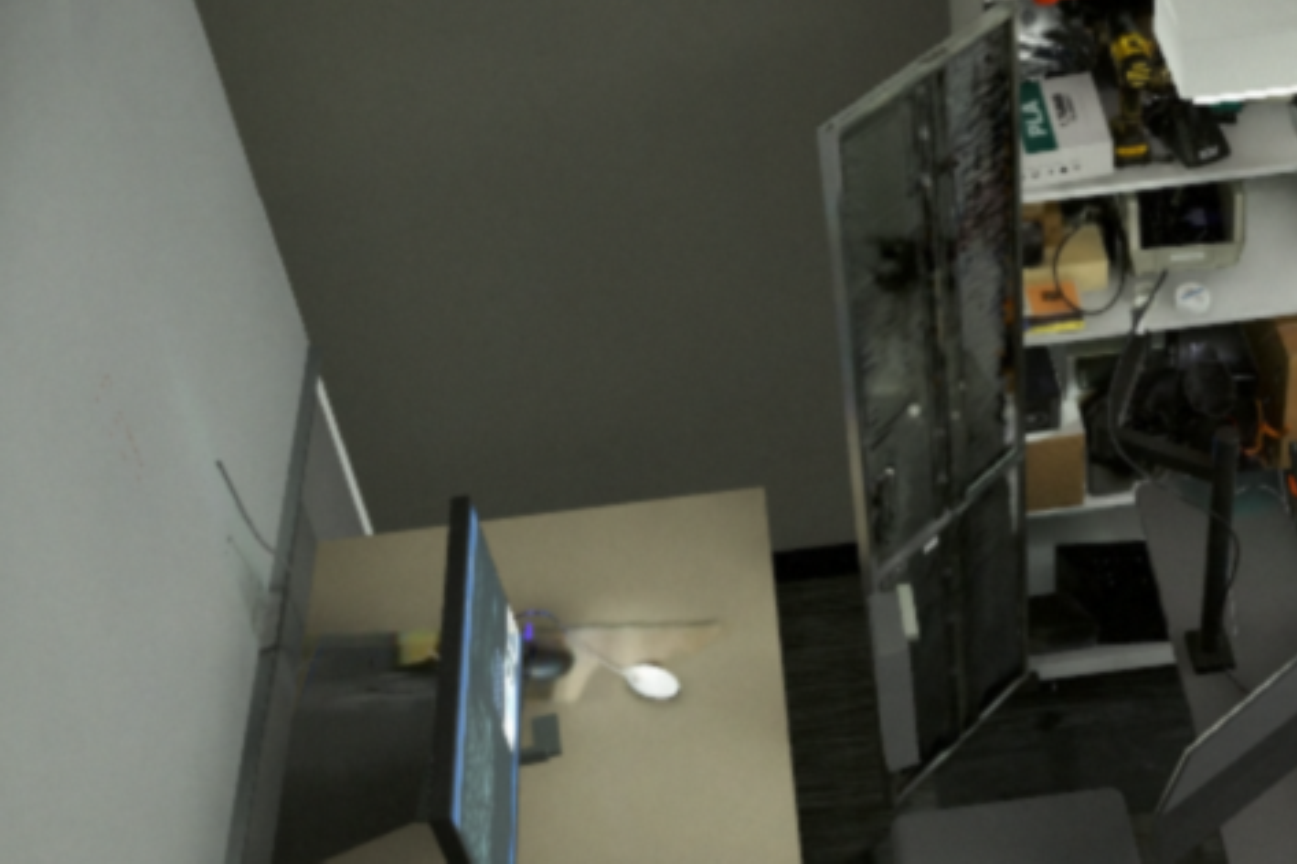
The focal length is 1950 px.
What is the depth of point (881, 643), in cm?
297.7
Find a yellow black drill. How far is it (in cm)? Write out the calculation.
Location: (1131, 69)
Edges: (1129, 19), (1129, 166)
Apparent size = 166 − 19 = 147 px
Actual size ≈ 24.6 cm
Distance from the camera = focal length × actual size ÷ apparent size = 1950 × 24.6 ÷ 147 = 326.3 cm
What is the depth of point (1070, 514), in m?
4.329
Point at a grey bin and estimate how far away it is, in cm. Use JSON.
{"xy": [1133, 253], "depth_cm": 348.6}
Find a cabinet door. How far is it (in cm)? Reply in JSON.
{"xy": [917, 511], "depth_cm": 338.8}
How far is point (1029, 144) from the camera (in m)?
3.225
